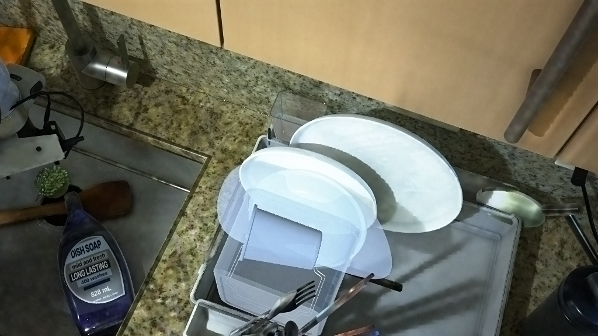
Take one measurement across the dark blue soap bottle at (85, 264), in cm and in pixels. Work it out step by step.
Actual span ≈ 11.1 cm
Edge pixels: (59, 273), (121, 252)
Span in the image = sqrt((121 - 59)^2 + (273 - 252)^2) = 65 px
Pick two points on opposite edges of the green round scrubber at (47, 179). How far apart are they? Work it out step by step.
Actual span ≈ 6.3 cm
Edge pixels: (35, 176), (68, 186)
Span in the image = sqrt((68 - 35)^2 + (186 - 176)^2) = 34 px
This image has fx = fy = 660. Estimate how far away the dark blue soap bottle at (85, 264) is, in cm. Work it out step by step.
Depth = focal length * actual span / span in the image = 660 * 11.1 / 65 = 112.7 cm
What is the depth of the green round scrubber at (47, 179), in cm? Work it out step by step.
Depth = focal length * actual span / span in the image = 660 * 6.3 / 34 = 122.3 cm
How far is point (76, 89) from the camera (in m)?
1.215
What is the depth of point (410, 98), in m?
0.507
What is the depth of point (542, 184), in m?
1.068
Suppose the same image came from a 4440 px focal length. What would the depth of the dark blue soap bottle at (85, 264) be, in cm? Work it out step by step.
Depth = focal length * actual span / span in the image = 4440 * 11.1 / 65 = 758.2 cm
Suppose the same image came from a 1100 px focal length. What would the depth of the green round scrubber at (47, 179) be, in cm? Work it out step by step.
Depth = focal length * actual span / span in the image = 1100 * 6.3 / 34 = 203.8 cm
